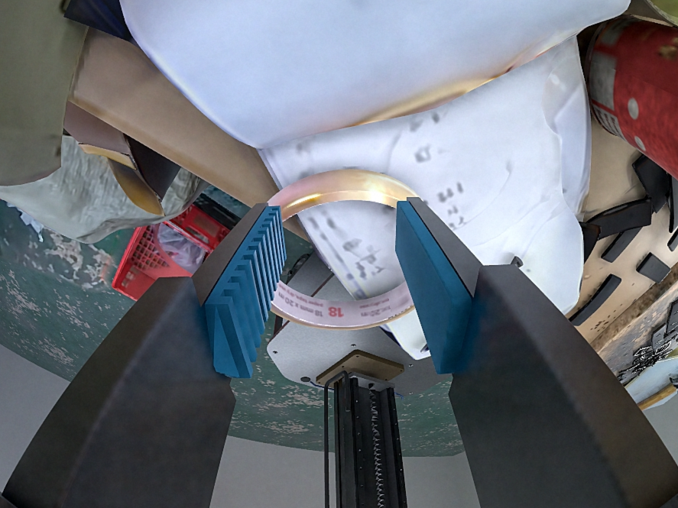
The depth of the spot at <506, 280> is 0.035 metres.
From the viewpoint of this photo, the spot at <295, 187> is 0.117 metres away.
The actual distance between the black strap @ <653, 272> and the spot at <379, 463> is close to 0.634 metres.
